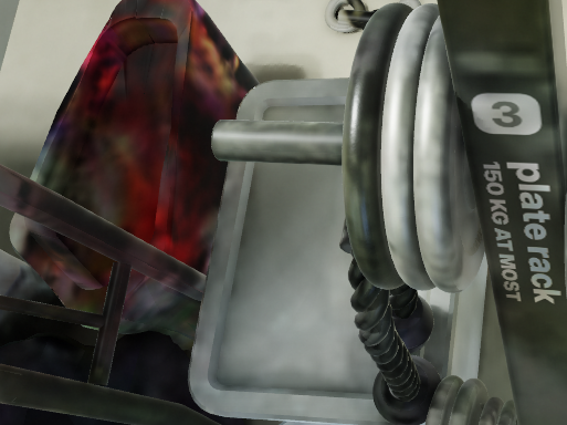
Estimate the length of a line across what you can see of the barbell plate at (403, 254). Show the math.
Physical span ≈ 14.5 cm
Opposite edges: (407, 284), (411, 12)
Apparent span = √((411 − 407)² + (284 − 12)²) = 272 px
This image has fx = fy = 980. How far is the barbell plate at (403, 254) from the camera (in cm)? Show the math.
Depth = focal length × physical span / apparent span = 980 × 14.5 / 272 = 52.2 cm
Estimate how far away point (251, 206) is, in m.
1.079
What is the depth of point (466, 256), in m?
0.541
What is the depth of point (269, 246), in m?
1.056
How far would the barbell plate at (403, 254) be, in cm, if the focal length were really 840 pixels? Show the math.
Depth = focal length × physical span / apparent span = 840 × 14.5 / 272 = 44.8 cm
